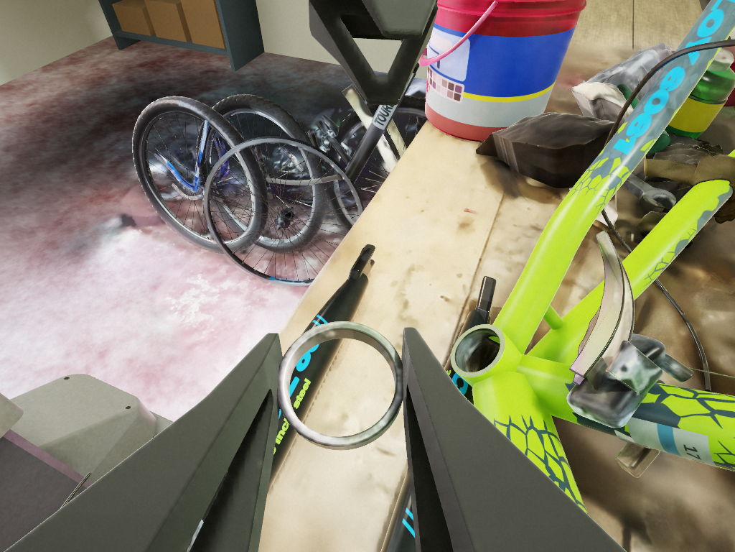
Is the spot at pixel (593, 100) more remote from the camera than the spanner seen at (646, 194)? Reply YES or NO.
NO

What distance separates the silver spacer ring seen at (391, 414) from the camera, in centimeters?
Its depth is about 11.0 cm.

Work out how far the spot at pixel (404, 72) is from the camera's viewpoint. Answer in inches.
It's about 7.9 in away.

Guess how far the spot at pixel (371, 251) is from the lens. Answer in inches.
About 15.3 in from the camera.

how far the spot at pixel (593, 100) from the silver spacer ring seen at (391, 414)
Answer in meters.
About 0.435 m, straight-line.

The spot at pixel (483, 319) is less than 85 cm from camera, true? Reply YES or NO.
YES

